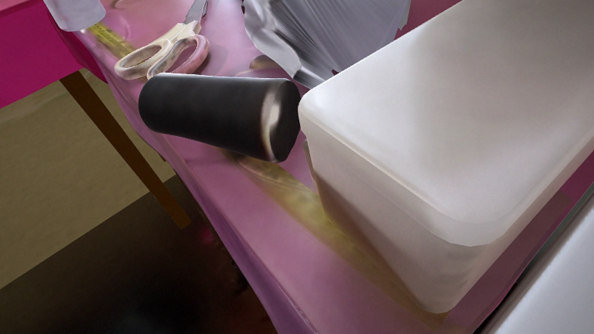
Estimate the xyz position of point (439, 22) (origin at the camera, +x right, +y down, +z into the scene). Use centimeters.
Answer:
(6.2, -6.3, 14.4)

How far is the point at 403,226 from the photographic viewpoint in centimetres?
10.7

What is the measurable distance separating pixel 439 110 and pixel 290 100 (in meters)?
0.10

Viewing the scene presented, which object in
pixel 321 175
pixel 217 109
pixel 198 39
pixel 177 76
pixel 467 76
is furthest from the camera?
pixel 198 39

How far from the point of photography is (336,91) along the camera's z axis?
0.13m

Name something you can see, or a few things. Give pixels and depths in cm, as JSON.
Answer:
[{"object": "cream handled scissors", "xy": [165, 55], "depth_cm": 30.3}, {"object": "black thread cone", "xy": [272, 134], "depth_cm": 17.7}]

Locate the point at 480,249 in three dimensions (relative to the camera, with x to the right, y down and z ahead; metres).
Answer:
(0.053, 0.024, 0.096)

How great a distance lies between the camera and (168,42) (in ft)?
1.04

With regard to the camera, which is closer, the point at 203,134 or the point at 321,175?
the point at 321,175

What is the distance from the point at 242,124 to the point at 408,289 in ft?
0.37

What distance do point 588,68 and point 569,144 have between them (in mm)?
37

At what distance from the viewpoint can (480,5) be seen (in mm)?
147

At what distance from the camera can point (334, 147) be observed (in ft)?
0.37

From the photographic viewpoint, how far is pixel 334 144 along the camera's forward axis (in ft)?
0.36

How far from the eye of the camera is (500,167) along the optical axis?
0.09 meters

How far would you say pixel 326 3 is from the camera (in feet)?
0.72

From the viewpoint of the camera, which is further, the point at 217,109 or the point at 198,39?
the point at 198,39
